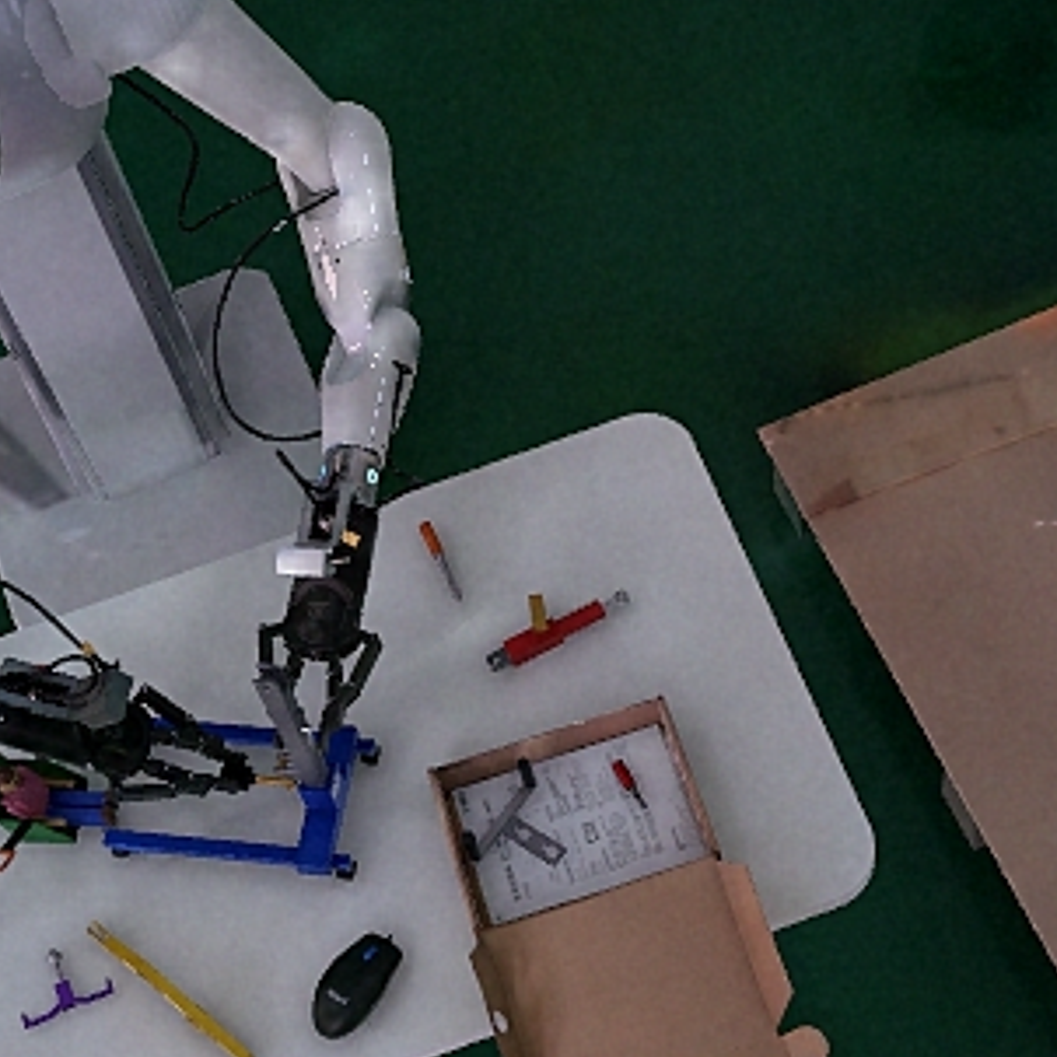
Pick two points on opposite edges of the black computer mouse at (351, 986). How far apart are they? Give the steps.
Actual size ≈ 10.8 cm
Edge pixels: (319, 1035), (384, 938)
Size in pixels = √((384 - 319)² + (1035 - 938)²) = 117 px
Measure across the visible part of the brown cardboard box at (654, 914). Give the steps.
Actual size ≈ 26.7 cm
Edge pixels: (476, 974), (752, 882)
Size in pixels = √((752 - 476)² + (974 - 882)²) = 291 px
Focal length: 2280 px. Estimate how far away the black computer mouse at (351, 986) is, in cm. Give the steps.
Depth = focal length · actual size / size in pixels = 2280 · 10.8 / 117 = 210.5 cm
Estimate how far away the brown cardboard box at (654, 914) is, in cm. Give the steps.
Depth = focal length · actual size / size in pixels = 2280 · 26.7 / 291 = 209.2 cm
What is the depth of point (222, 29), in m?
2.09
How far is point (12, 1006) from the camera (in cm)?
220.1
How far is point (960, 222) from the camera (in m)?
3.50
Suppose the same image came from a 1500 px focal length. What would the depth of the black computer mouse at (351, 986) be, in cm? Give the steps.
Depth = focal length · actual size / size in pixels = 1500 · 10.8 / 117 = 138.5 cm
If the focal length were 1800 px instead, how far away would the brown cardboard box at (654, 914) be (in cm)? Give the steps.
Depth = focal length · actual size / size in pixels = 1800 · 26.7 / 291 = 165.2 cm
